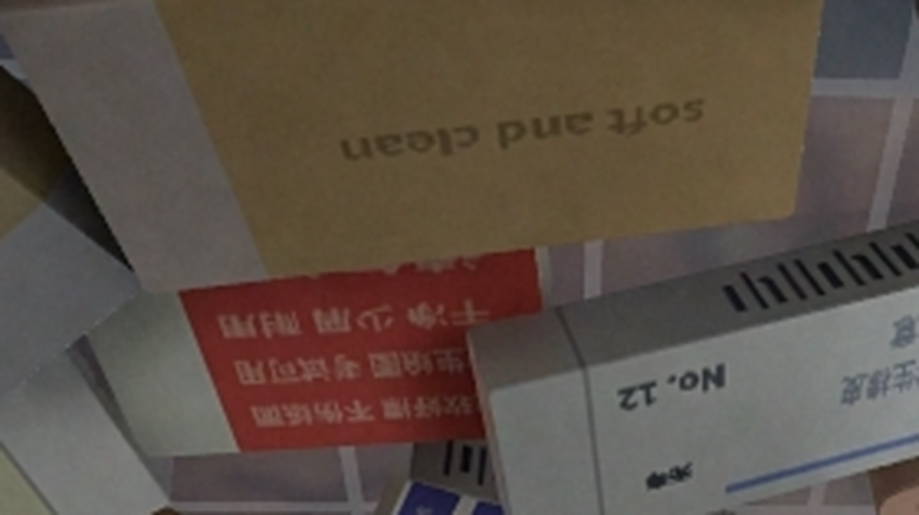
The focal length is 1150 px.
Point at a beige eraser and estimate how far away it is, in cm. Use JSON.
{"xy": [287, 129], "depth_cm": 7.8}
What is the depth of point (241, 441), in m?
0.119
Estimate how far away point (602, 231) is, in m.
0.090
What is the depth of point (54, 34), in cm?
7.0
